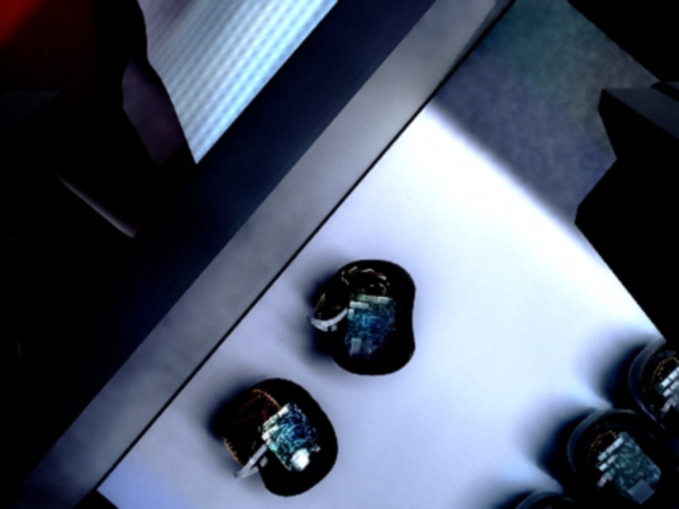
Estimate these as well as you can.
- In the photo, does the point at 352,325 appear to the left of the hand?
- no
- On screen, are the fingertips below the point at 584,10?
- Yes.
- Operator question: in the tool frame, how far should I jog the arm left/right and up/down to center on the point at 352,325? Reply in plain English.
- Move 1.9 centimeters to the right and 25.7 centimeters down.
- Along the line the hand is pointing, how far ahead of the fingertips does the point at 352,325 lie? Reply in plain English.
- Estimated 30.1 centimeters.
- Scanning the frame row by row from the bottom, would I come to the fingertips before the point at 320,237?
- No.
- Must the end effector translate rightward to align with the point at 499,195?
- yes
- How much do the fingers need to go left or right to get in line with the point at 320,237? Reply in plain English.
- 0.5 centimeters to the left, approximately.
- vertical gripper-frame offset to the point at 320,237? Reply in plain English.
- Target offset 21.3 centimeters down.
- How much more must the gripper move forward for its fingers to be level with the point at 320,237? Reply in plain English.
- About 36.5 centimeters, forward only.
